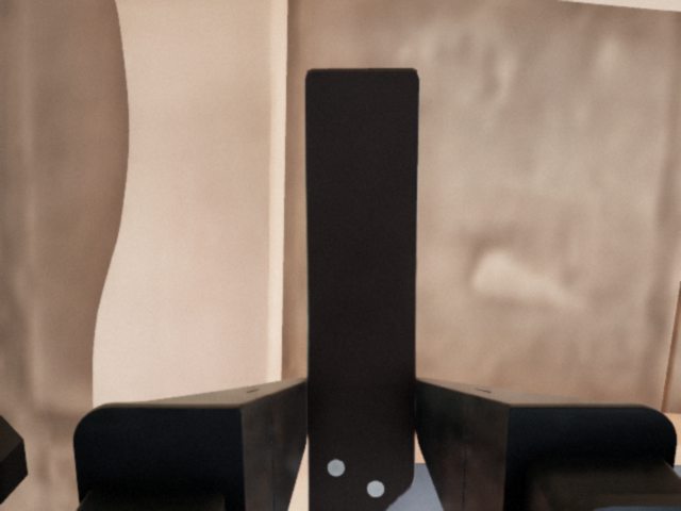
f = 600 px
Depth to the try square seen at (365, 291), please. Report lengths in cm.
16.0 cm or so.

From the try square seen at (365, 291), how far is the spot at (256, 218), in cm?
Just about 5.1 cm.

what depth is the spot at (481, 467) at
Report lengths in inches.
The spot at (481, 467) sits about 4.5 in away.

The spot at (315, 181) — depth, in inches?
The spot at (315, 181) sits about 6.2 in away.

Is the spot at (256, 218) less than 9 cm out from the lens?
no

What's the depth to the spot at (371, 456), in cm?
Close to 16.5 cm.

